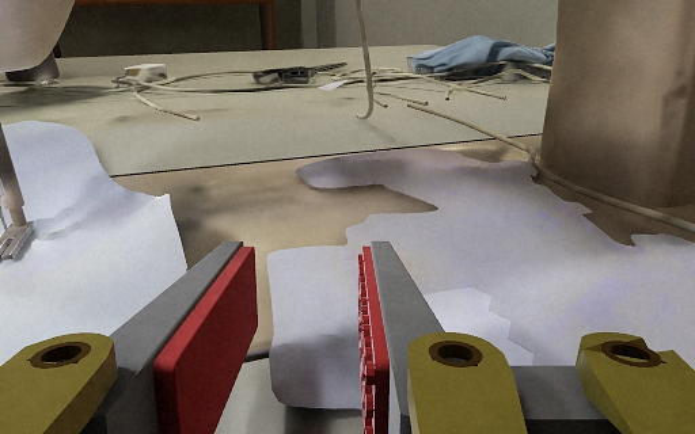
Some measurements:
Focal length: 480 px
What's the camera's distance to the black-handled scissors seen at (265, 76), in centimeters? About 61.1 cm.
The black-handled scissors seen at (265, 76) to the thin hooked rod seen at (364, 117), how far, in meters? About 0.280 m.
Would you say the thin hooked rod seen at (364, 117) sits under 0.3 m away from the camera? No.
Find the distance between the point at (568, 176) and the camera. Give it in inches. About 10.6 in.
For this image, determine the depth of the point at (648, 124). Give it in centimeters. About 22.4 cm.
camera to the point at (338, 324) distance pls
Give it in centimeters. About 13.7 cm.
